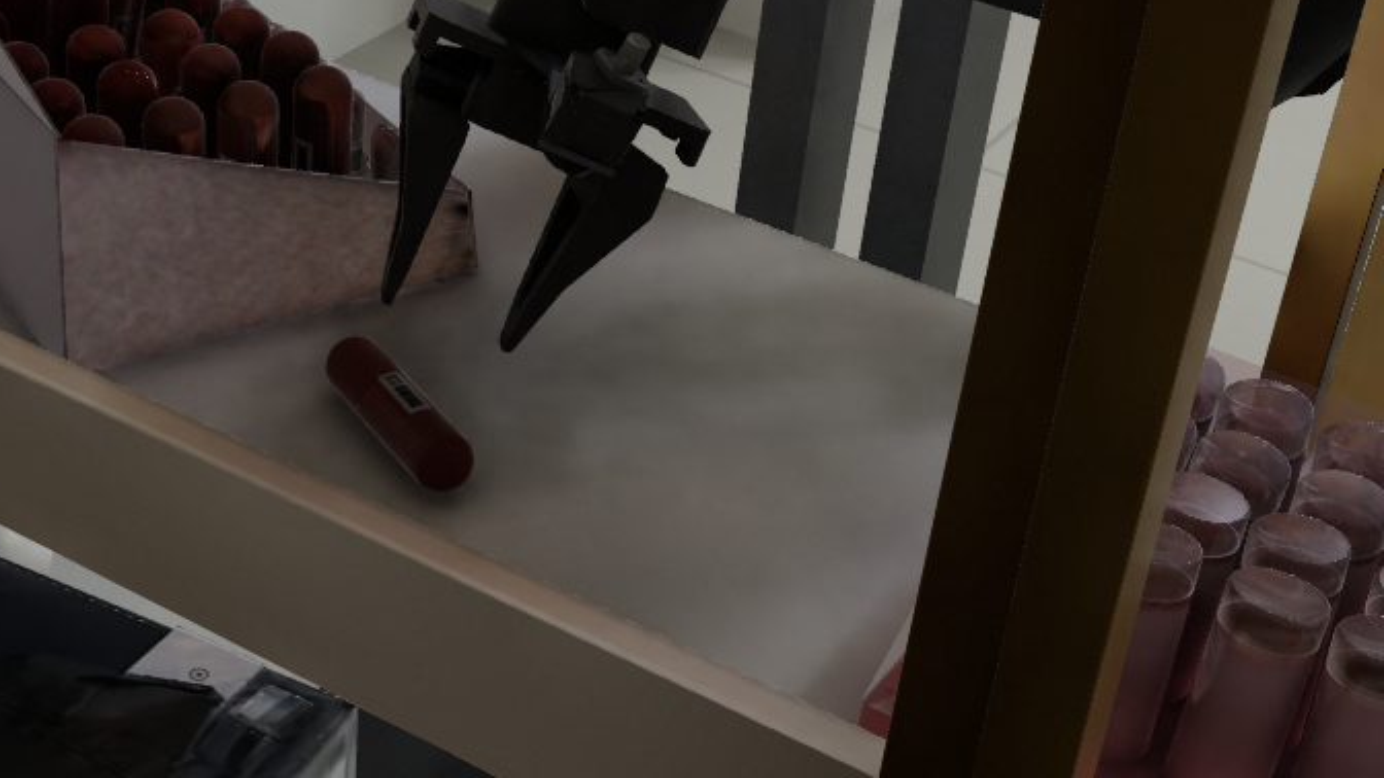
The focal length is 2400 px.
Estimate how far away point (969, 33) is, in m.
1.472
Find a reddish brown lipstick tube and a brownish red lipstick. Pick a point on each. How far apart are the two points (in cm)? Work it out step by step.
Reddish brown lipstick tube: pixel (414, 447), depth ≈ 78.8 cm
Brownish red lipstick: pixel (330, 101), depth ≈ 86.2 cm
Gap across the image ≈ 12.6 cm
Depth gap = 86.2 − 78.8 = 7.4 cm
Total distance = √(gap across the image² + depth gap²) = √(12.6² + 7.4²) = 14.6 cm
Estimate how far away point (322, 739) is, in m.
1.287
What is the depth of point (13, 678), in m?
1.305
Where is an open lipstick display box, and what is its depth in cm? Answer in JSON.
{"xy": [21, 219], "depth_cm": 83.4}
